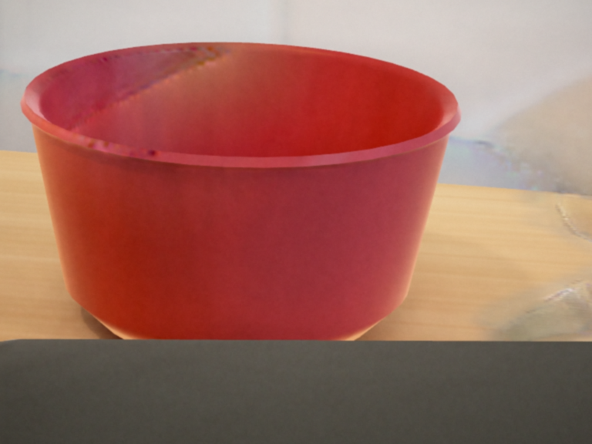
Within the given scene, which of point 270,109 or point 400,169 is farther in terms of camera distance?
point 270,109

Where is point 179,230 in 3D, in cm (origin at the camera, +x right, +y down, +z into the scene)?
(-2.5, 0.2, 41.1)

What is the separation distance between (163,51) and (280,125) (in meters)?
0.04

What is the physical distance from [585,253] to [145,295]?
144 mm

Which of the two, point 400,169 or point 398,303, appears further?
point 398,303

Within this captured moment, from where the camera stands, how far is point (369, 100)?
48.3 cm

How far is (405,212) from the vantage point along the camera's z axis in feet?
1.41

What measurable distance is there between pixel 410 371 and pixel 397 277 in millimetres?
72

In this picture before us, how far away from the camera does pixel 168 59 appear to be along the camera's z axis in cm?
49.0

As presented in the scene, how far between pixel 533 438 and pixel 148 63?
186mm

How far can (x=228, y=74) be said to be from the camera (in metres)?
0.49

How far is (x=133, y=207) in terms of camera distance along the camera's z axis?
16.24 inches

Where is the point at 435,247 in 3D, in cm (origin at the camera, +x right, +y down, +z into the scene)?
(3.8, 0.7, 51.5)

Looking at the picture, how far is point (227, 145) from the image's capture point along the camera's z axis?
497 mm

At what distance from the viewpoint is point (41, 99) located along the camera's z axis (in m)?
0.45

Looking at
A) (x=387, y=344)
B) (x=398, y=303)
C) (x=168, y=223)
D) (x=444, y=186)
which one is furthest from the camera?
(x=444, y=186)

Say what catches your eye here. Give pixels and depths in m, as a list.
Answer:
- red bowl (245, 179): 0.403 m

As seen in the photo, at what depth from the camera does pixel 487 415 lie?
1.145 feet
